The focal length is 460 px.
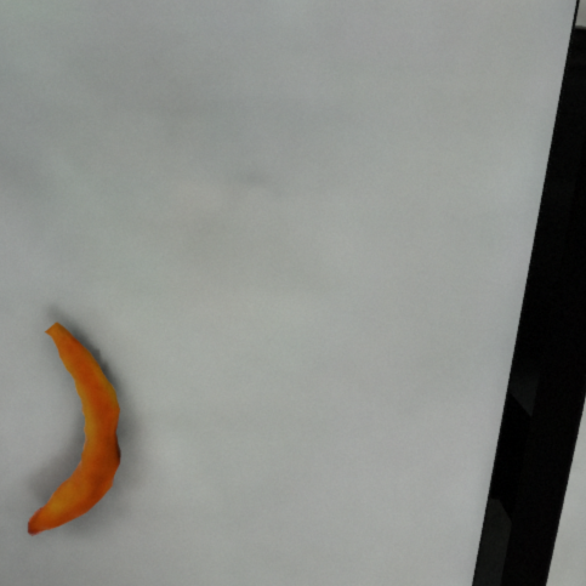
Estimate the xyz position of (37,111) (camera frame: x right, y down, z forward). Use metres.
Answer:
(-0.082, -0.059, 0.143)

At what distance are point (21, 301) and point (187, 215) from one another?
0.218ft

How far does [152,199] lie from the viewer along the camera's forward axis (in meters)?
0.151

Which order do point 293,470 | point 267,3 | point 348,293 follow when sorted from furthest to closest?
point 293,470, point 348,293, point 267,3

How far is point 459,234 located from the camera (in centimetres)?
15.2

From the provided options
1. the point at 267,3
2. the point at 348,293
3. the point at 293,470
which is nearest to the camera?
the point at 267,3

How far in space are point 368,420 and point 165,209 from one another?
10.4cm

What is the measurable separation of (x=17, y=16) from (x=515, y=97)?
0.516ft

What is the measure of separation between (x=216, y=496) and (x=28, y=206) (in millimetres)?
125

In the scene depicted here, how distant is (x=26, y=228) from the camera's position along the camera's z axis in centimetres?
15.5

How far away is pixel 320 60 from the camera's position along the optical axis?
0.136 meters

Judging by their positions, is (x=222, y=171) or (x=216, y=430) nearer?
(x=222, y=171)

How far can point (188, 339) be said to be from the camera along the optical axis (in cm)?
16.6

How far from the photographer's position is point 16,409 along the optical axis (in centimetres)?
17.6

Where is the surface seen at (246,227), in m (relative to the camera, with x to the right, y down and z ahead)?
(-0.015, -0.023, 0.153)

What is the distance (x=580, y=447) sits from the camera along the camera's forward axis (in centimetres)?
16.5

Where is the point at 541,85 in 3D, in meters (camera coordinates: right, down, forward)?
(0.079, -0.066, 0.137)

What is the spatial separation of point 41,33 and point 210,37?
2.06 inches

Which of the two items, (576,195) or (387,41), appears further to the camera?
(576,195)

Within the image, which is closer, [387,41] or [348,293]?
[387,41]

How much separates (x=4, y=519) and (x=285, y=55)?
7.90 inches

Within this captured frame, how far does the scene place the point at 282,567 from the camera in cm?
19.5

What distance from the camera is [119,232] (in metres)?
0.155
